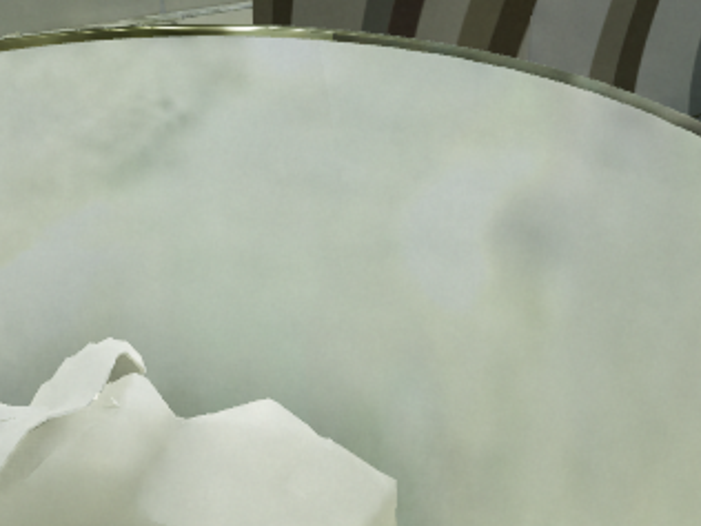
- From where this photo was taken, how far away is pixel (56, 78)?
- 11.8 cm
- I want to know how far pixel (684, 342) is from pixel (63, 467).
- 5.0 cm
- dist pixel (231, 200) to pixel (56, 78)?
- 2.1 cm
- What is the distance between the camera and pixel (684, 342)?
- 10.0 cm
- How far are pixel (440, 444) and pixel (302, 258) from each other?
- 2.4 cm
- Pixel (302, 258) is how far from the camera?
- 12.6 cm
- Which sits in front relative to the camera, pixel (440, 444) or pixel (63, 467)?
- pixel (63, 467)
